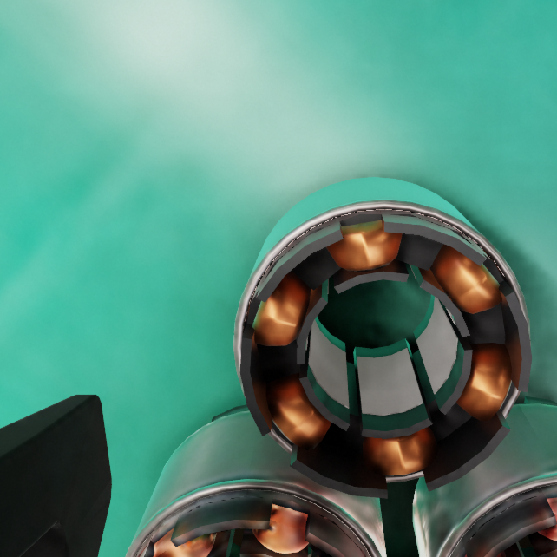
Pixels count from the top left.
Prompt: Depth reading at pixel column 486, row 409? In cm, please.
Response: 10.9 cm

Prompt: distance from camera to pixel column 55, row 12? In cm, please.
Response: 13.7 cm

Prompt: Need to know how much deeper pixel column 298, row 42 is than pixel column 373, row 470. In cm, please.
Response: 2.0 cm

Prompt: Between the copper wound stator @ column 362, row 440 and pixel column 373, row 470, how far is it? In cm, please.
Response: 0.6 cm

